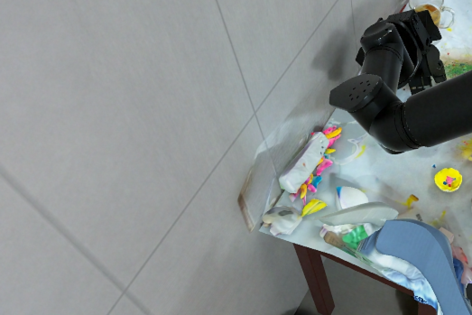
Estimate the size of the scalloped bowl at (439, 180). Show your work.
Actual size: about 5.1 cm
Edges: (440, 171), (457, 188)
Apparent size = sqrt((457 - 440)^2 + (188 - 171)^2) = 24 px
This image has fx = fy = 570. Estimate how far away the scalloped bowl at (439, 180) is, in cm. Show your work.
Depth = focal length * actual size / apparent size = 570 * 5.1 / 24 = 121.1 cm
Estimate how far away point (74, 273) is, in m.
0.796
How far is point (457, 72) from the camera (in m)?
1.406
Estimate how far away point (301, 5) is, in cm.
110.4
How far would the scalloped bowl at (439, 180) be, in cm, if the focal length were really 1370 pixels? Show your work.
Depth = focal length * actual size / apparent size = 1370 * 5.1 / 24 = 291.1 cm
